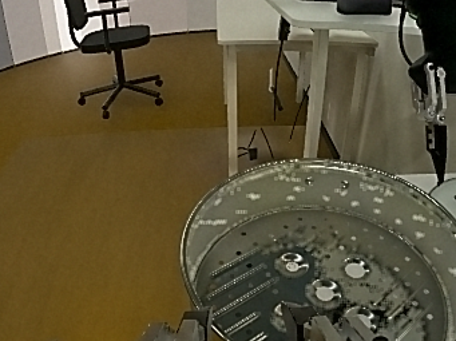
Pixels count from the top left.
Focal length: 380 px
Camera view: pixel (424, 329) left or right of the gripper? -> I'm going with right.
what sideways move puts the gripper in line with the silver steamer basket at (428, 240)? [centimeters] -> Estimate: 22.5 cm right.
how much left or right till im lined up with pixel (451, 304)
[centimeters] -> Probably 22.7 cm right.
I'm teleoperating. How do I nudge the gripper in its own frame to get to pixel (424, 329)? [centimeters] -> You'd move 19.0 cm right, 7.3 cm down and 12.5 cm forward.
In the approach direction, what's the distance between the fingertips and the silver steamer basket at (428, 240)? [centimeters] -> Looks like 19.4 cm.
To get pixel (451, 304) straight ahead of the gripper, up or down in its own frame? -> Go down.
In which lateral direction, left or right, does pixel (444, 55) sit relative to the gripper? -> Pixel (444, 55)? right.
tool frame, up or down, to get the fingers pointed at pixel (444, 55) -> In the end effector's frame, the vertical direction toward pixel (444, 55) is up.
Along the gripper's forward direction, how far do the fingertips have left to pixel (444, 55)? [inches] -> Looks like 4.2 in.
